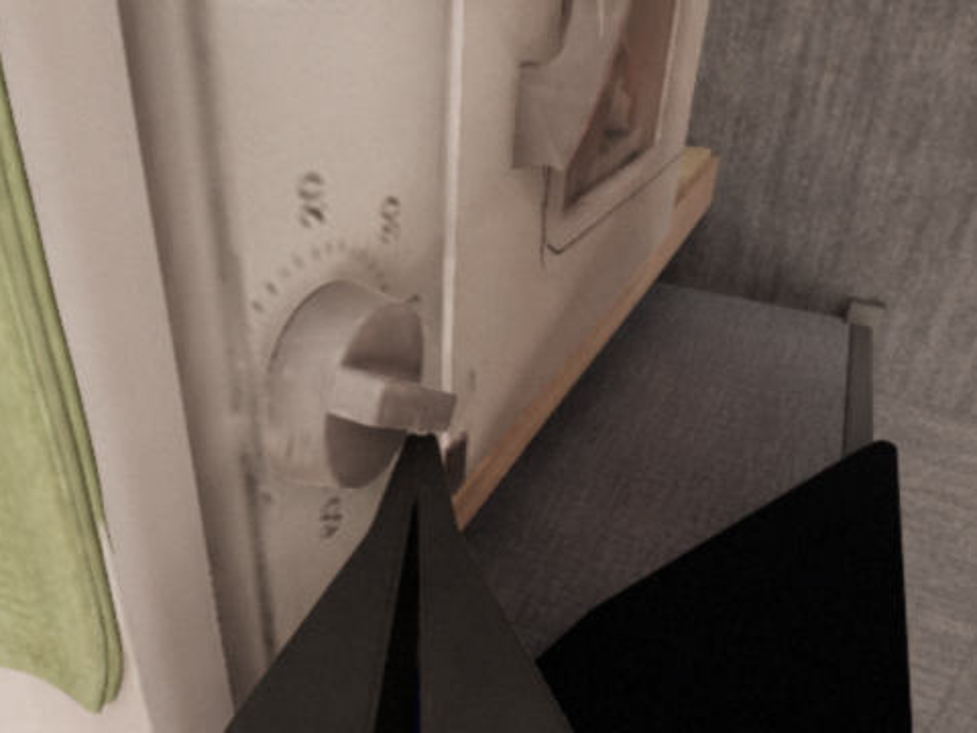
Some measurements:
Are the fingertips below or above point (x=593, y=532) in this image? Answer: Above.
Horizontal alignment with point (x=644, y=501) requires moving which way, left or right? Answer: Right.
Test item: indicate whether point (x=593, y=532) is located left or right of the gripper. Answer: Right.
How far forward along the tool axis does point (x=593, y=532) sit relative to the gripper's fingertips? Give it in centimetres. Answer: 15.9 centimetres.
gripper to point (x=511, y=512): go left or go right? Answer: Right.
